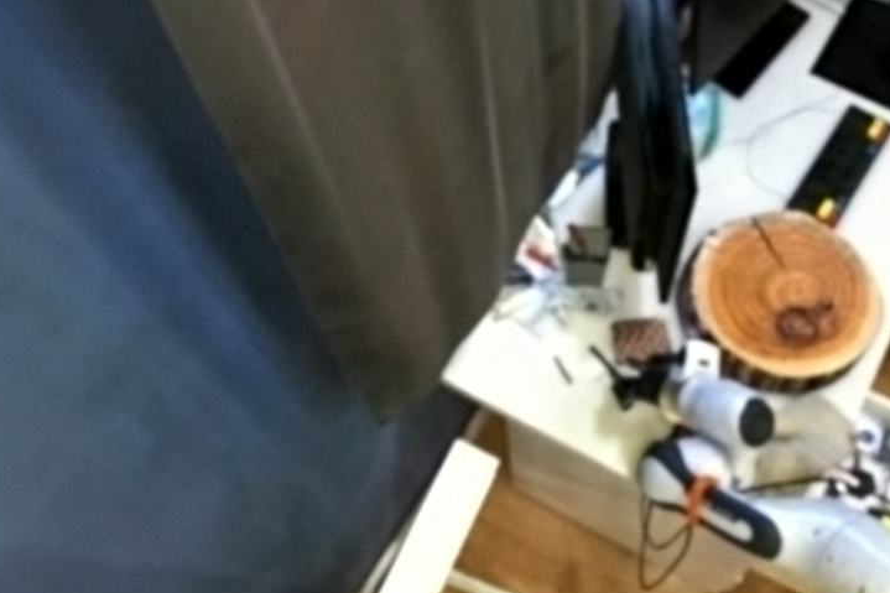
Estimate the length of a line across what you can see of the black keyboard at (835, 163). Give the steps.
True span ~ 10.3 cm
Edges: (818, 153), (862, 180)
Apparent span = sqrt((862 - 818)**2 + (180 - 153)**2) = 52 px
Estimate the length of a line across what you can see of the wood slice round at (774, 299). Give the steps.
True span ~ 35.1 cm
Edges: (698, 242), (857, 362)
Apparent span = sqrt((857 - 698)**2 + (362 - 242)**2) = 199 px
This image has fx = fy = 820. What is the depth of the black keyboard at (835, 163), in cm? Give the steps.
Depth = focal length * true span / apparent span = 820 * 10.3 / 52 = 162.4 cm
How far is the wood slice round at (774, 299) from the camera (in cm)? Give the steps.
Depth = focal length * true span / apparent span = 820 * 35.1 / 199 = 144.6 cm
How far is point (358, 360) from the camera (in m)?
1.085
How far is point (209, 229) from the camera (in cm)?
86.4
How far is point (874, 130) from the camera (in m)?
1.665
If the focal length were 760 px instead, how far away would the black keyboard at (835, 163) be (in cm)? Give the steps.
Depth = focal length * true span / apparent span = 760 * 10.3 / 52 = 150.5 cm
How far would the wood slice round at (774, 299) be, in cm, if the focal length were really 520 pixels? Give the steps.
Depth = focal length * true span / apparent span = 520 * 35.1 / 199 = 91.7 cm
